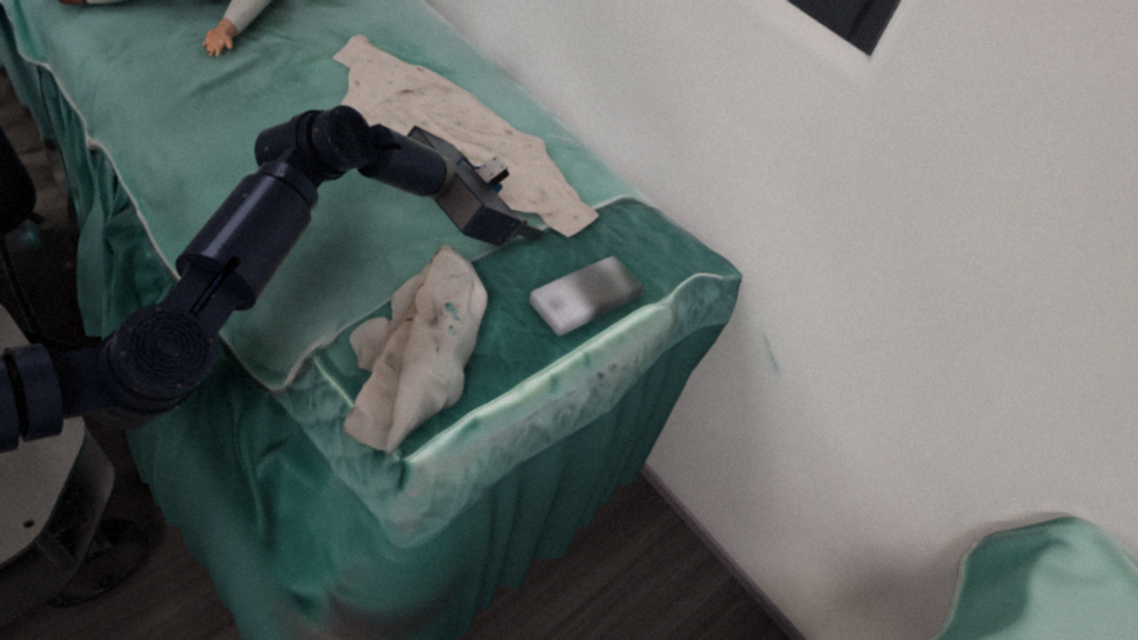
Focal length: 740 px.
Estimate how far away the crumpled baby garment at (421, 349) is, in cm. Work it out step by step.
Actual span ≈ 22.6 cm
Endpoints: (343, 424), (485, 289)
Apparent span = sqrt((485 - 343)^2 + (424 - 289)^2) = 196 px
Depth = focal length * actual span / apparent span = 740 * 22.6 / 196 = 85.3 cm
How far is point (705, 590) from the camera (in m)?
1.47
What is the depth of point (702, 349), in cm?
119.3
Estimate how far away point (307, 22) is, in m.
1.30
